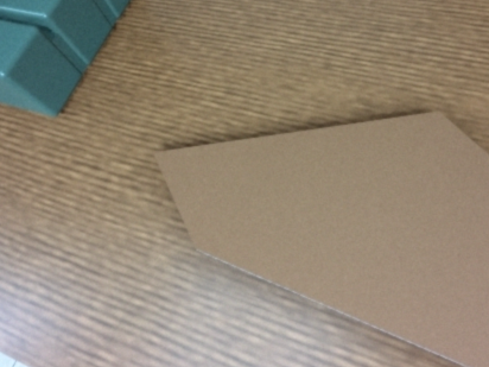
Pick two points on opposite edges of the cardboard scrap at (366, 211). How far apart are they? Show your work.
Physical size ~ 5.2 cm
Edge pixels: (325, 306), (408, 115)
Size in the image = sqrt((408 - 325)**2 + (306 - 115)**2) = 208 px
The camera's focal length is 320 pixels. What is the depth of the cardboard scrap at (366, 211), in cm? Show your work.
Depth = focal length * physical size / size in the image = 320 * 5.2 / 208 = 8.0 cm
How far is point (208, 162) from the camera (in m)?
0.09
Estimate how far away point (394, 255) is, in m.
0.07
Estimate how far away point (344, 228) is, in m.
0.08
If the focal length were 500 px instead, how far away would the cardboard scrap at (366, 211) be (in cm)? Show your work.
Depth = focal length * physical size / size in the image = 500 * 5.2 / 208 = 12.5 cm
